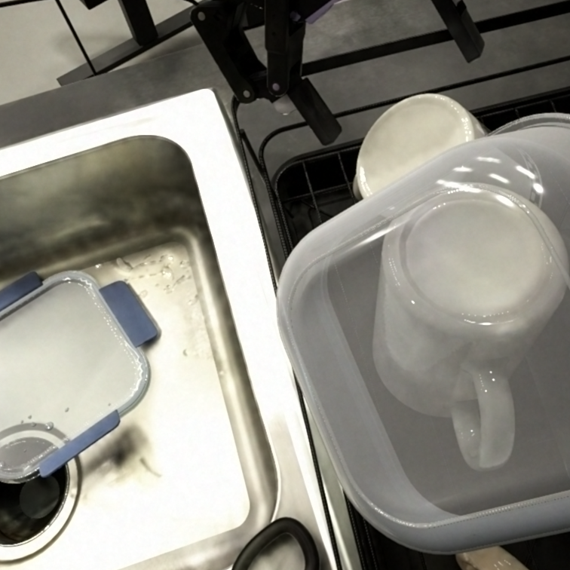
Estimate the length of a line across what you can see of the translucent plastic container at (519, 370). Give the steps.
Actual span ~ 14.4 cm
Edges: (446, 150), (526, 539)
Apparent span = sqrt((526 - 446)**2 + (539 - 150)**2) = 397 px
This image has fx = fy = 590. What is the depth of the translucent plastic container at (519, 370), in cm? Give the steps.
Distance from the camera = focal length * actual span / apparent span = 590 * 14.4 / 397 = 21.4 cm
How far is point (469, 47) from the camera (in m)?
0.283
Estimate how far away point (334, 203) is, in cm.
46.0
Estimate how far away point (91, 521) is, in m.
0.505
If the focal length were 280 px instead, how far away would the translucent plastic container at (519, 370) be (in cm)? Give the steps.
Distance from the camera = focal length * actual span / apparent span = 280 * 14.4 / 397 = 10.2 cm
